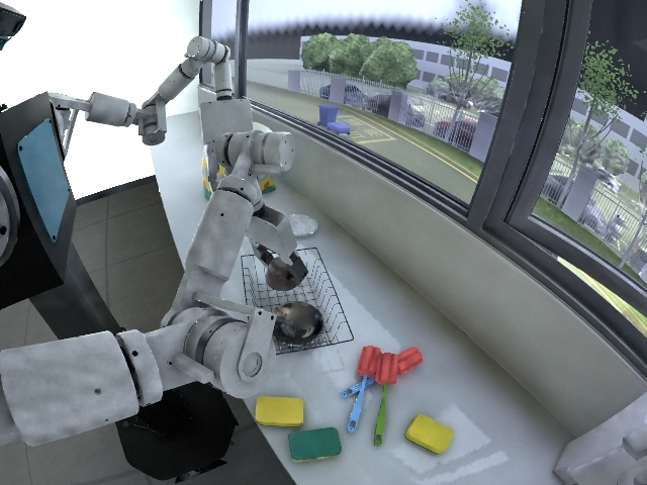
How far is it from the spot at pixel x=529, y=416 over to the red brush near x=366, y=359 in cm?
53.2 centimetres
Depth of the spot at pixel x=529, y=416 from the viewer in cm?
56.4 centimetres
Work out how far the spot at pixel x=494, y=423 is from the camera's viewpoint. Use cm.
56.3 centimetres
Can you measure the spot at pixel x=494, y=423 to the spot at pixel x=292, y=307 in cm?
67.4 centimetres
Estimate depth: the red brush near x=366, y=359. Use cm.
68.1 centimetres
Say how far the spot at pixel x=407, y=400 is from the spot at pixel x=315, y=383. Use cm.
24.1 centimetres
From where the camera sits, does the spot at pixel x=407, y=400 lie nearer than the spot at pixel x=292, y=307? Answer yes or no.
yes
From the viewpoint of this shot, is the spot at pixel x=315, y=383 under 90 centimetres away? Answer yes or no.
yes
